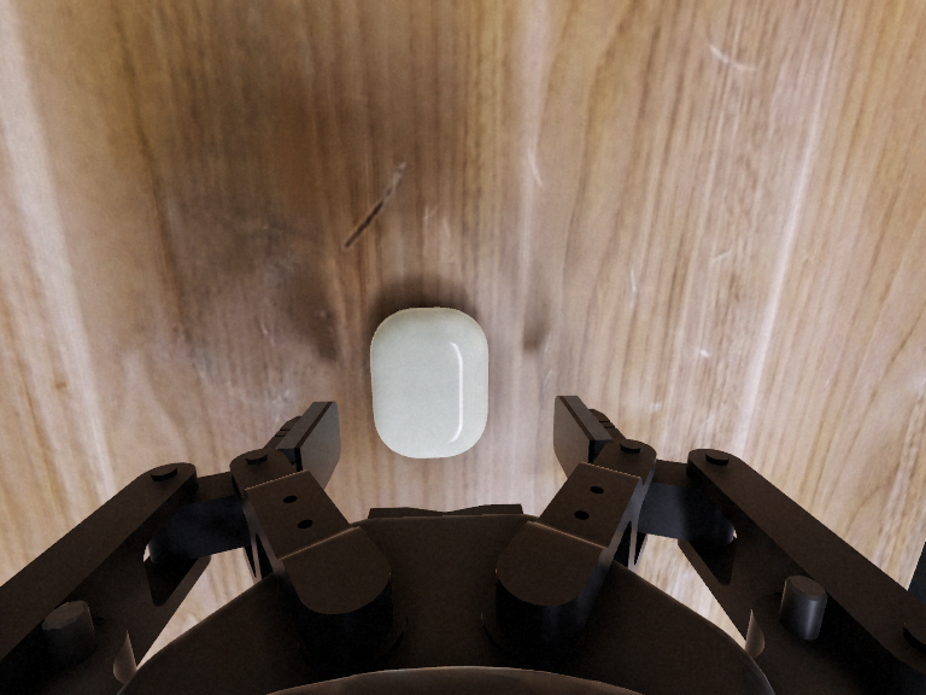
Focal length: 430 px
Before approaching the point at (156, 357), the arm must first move 116 millimetres to the left and 17 millimetres up.
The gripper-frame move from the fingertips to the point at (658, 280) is 87 millimetres to the right, 46 millimetres up and 32 millimetres forward.
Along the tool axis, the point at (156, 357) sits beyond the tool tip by 28 millimetres.
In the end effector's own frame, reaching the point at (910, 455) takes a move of 221 millimetres to the right, 37 millimetres down and 37 millimetres forward.
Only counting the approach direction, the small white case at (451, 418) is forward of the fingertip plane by 9 millimetres.
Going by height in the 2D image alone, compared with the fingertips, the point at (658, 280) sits higher.
